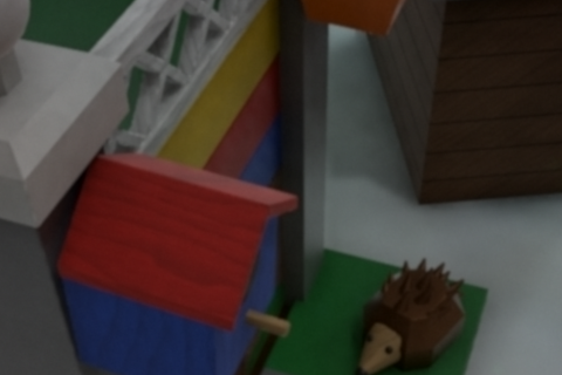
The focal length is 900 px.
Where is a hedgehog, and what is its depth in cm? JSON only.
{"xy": [396, 325], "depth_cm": 34.7}
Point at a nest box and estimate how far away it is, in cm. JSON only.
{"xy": [164, 279], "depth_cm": 16.4}
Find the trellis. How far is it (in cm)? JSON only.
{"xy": [156, 110], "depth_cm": 22.3}
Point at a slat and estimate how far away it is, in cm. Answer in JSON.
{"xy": [219, 115], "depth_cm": 26.1}
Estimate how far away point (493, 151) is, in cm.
41.5
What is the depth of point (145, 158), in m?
0.183
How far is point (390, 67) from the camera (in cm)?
47.7
